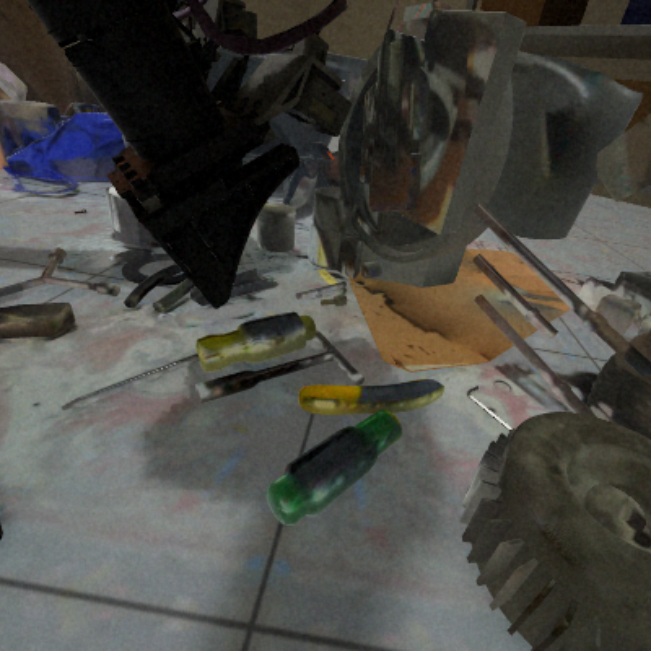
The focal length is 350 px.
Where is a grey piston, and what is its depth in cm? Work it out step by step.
Position in the image: (274, 220)
Edge pixels: (276, 203), (276, 252)
Apparent span = 252 - 203 = 49 px
Physical span ≈ 7.2 cm
Distance from the camera = focal length * physical span / apparent span = 350 * 7.2 / 49 = 51.4 cm
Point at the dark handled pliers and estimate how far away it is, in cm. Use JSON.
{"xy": [142, 288], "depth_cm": 38.2}
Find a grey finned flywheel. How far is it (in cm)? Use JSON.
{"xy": [589, 503], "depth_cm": 18.4}
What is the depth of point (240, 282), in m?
0.445
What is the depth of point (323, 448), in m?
0.217
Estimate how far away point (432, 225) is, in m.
0.332
